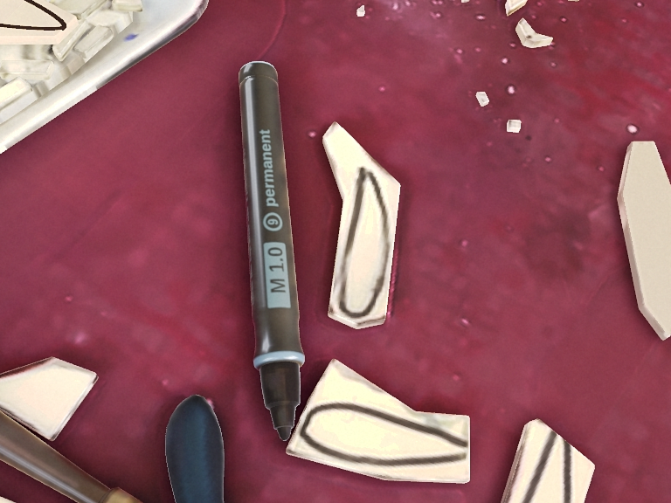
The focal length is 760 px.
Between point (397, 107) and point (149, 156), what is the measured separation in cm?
9.3

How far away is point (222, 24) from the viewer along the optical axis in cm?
29.5

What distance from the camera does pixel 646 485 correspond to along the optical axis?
0.234 meters

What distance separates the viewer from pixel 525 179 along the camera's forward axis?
277mm

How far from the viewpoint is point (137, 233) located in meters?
0.255

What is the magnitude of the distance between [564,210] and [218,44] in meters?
0.144

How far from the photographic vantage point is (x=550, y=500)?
0.225 m

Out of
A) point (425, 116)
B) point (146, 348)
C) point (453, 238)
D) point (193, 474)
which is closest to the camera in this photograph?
point (193, 474)

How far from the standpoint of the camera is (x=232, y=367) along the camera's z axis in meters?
0.238

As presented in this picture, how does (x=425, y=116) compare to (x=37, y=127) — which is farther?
(x=425, y=116)

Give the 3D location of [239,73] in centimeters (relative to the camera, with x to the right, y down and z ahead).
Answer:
(-3.4, -6.4, 27.4)

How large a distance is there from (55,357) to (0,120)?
86 millimetres

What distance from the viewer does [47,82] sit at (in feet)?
0.869

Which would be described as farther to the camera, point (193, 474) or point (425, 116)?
point (425, 116)

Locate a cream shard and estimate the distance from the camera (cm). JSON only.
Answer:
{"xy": [52, 403], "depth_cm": 22.6}

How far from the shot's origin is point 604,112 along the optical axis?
0.292m

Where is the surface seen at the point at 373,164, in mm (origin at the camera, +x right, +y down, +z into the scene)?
(14, -31, 269)

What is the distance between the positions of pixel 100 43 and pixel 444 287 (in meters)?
0.150

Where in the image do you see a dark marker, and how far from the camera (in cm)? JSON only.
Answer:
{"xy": [279, 366], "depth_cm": 22.6}
